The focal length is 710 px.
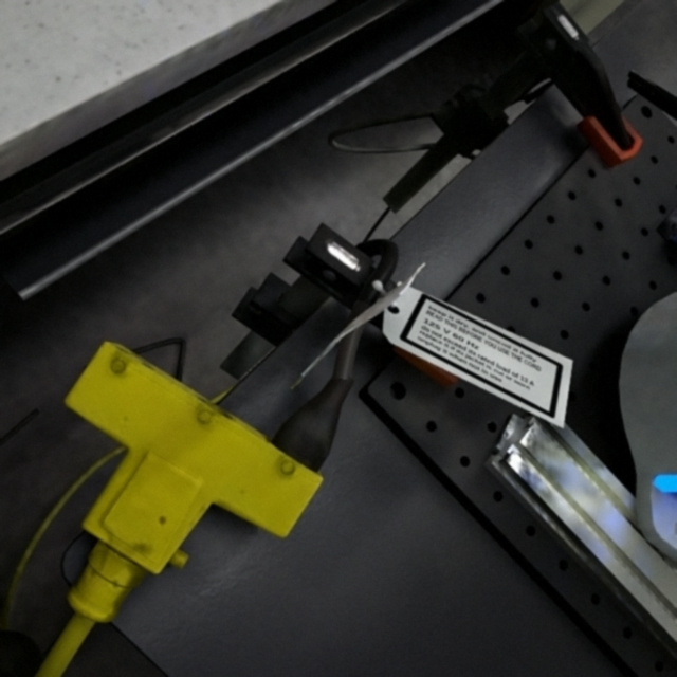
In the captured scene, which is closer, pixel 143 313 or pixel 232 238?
pixel 143 313

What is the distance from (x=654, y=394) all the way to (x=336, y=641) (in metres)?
0.199

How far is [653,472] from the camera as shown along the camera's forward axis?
1.179 ft

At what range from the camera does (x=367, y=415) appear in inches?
14.24

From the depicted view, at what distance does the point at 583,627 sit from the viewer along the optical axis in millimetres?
369

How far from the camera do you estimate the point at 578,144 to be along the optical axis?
463 mm

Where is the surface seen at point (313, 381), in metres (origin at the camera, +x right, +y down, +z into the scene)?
(-0.012, 0.022, 0.356)

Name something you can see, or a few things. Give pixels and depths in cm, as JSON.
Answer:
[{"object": "warning tag", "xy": [511, 363], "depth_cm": 32.9}, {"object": "power splitter", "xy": [214, 463], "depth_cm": 28.7}]

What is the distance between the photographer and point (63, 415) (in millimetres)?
1066

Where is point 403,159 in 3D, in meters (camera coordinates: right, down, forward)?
(0.129, -0.356, 1.408)

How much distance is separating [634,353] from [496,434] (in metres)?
0.087

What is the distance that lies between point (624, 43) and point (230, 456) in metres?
0.417

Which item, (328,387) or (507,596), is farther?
(507,596)

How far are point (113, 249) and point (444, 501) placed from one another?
92.6 centimetres

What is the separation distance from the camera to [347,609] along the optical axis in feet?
1.092

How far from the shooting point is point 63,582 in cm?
100.9

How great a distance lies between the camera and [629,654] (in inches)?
14.37
